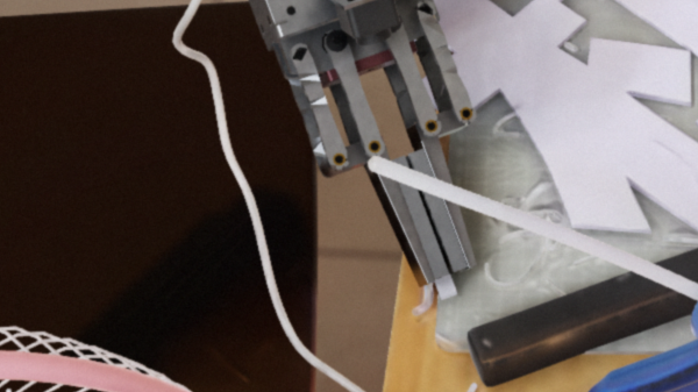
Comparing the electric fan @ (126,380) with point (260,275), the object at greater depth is point (260,275).
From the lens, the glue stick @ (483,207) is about 1.15 metres away.
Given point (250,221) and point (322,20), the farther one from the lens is point (250,221).
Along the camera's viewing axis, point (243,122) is 1.81 metres out.
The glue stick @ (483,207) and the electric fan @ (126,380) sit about 0.35 metres from each other.
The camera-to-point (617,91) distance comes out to 1.39 metres.
